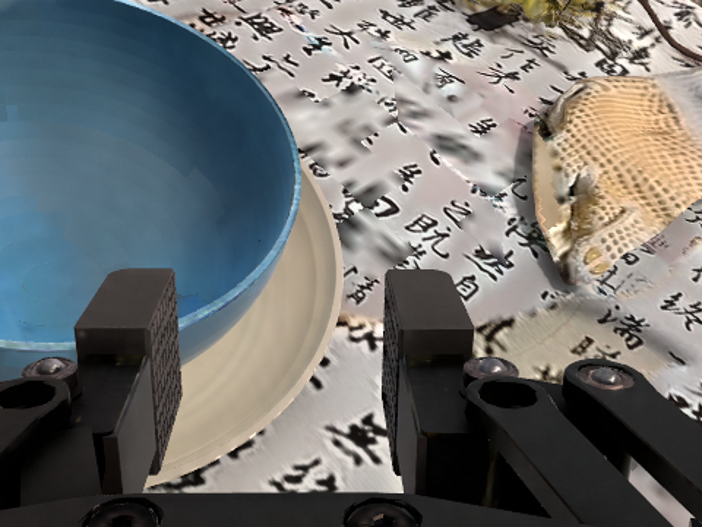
When the point at [445, 312] and the white yellow work glove at [588, 154] are compared by camera distance, the farther is the white yellow work glove at [588, 154].
From the look of it, the point at [146, 273] is 10.3 centimetres from the camera.
The distance from the camera to the point at [35, 81] is 30.9 centimetres.
The point at [225, 450] has a depth from the camera of 25.2 centimetres.
The point at [250, 312] has a depth from the camera of 31.5 centimetres.
The estimated distance from the point at [560, 390] to the white yellow work glove at [588, 154] is 35.3 centimetres.
